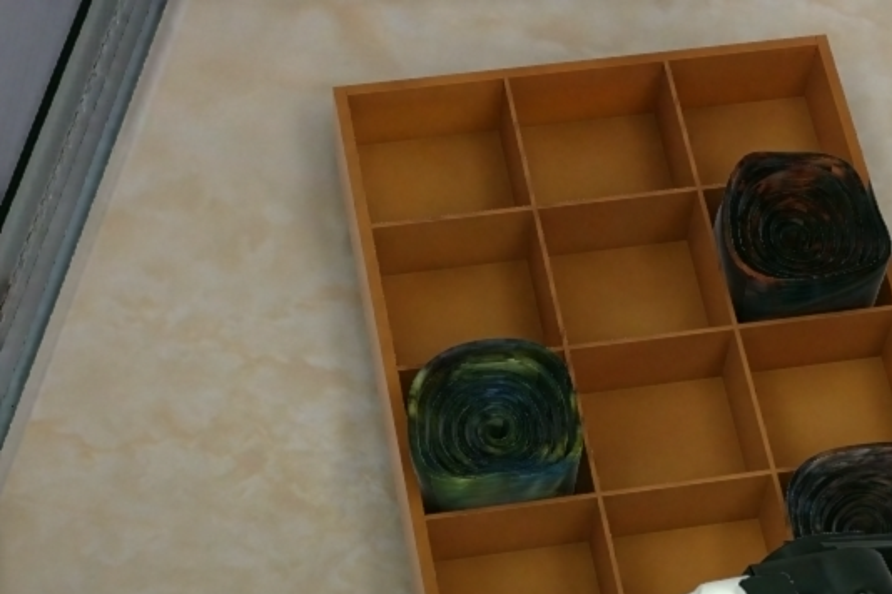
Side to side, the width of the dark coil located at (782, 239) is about 0.08 m.
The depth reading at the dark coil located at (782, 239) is 1.31 m.
